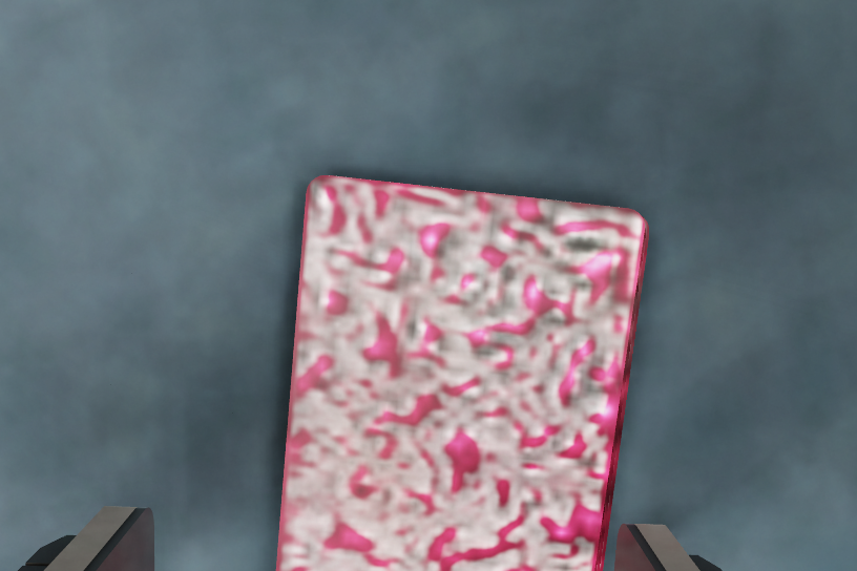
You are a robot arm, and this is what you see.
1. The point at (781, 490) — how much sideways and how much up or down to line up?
0.075 metres to the right, 0.005 metres up.
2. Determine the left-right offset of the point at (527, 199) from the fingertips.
0.025 metres to the right.
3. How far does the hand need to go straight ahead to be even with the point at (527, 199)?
About 0.013 metres.
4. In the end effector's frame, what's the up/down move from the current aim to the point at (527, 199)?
0.060 metres up.
